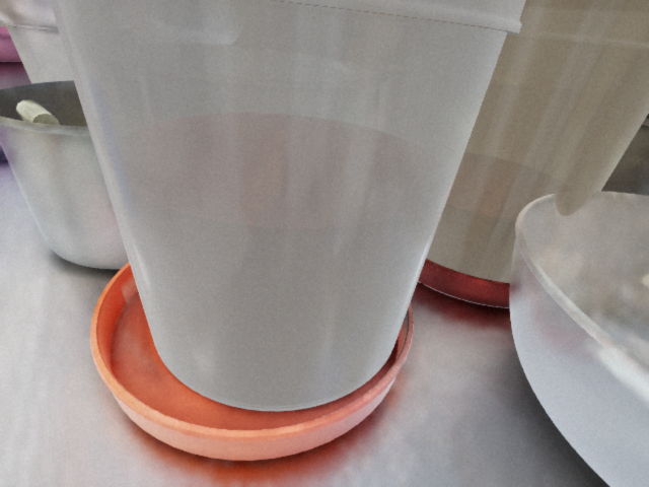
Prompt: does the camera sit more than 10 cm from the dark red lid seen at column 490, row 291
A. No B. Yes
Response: B. Yes

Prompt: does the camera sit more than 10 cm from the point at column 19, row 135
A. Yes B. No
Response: A. Yes

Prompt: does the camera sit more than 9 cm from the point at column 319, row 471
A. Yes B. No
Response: A. Yes

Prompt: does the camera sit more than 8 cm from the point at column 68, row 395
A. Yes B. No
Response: A. Yes

